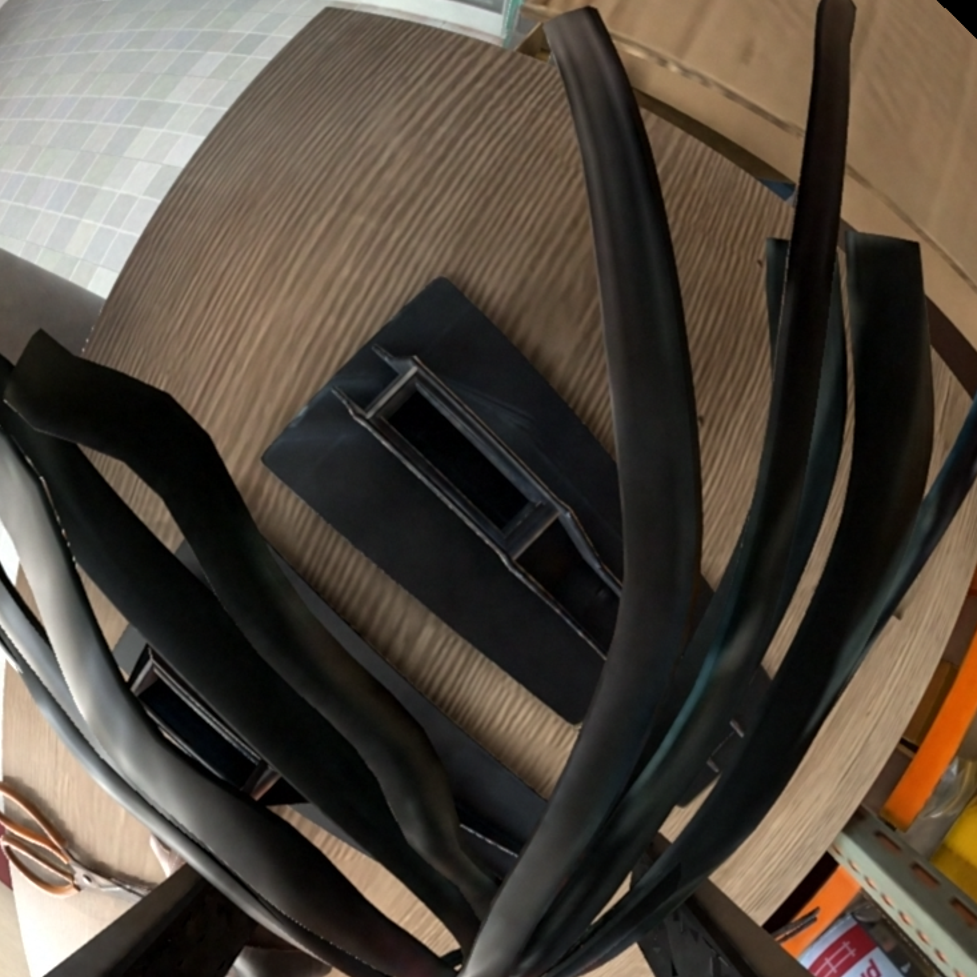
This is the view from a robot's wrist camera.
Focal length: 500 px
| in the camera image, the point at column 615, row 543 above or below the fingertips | above |
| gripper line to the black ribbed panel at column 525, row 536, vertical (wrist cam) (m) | 0.082 up |
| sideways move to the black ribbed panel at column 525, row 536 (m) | 0.025 right |
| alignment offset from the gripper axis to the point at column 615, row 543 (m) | 0.076 right / 0.087 up |
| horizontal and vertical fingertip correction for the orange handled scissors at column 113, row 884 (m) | 0.246 left / 0.156 down |
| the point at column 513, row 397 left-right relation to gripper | right |
